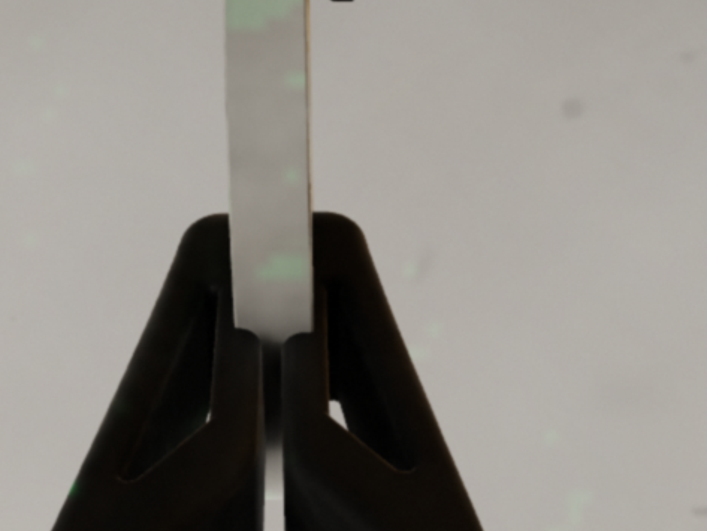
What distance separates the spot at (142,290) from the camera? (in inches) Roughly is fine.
Its depth is about 23in.
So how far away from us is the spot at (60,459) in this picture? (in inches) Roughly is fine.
About 22in.
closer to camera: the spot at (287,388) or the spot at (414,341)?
The spot at (287,388).
